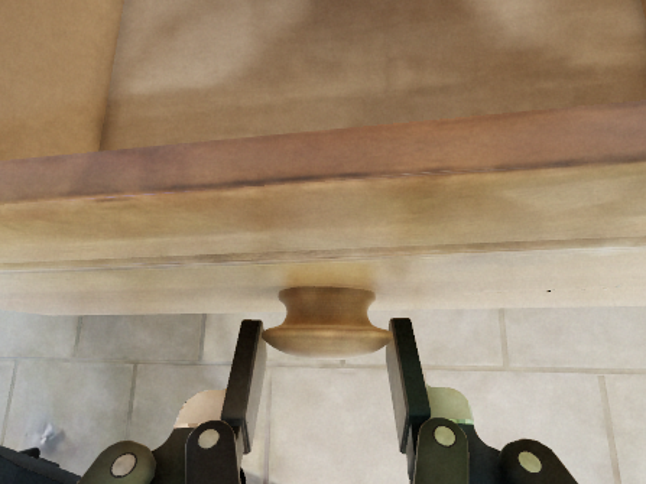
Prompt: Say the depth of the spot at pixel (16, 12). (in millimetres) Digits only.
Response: 207

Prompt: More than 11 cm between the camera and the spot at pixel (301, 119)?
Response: Yes

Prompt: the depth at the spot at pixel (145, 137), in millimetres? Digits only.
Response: 255

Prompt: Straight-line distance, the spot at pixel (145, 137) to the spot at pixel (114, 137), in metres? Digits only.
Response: 0.022

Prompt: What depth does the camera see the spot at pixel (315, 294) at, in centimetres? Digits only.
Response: 12.4

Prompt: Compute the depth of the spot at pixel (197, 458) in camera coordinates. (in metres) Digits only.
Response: 0.093

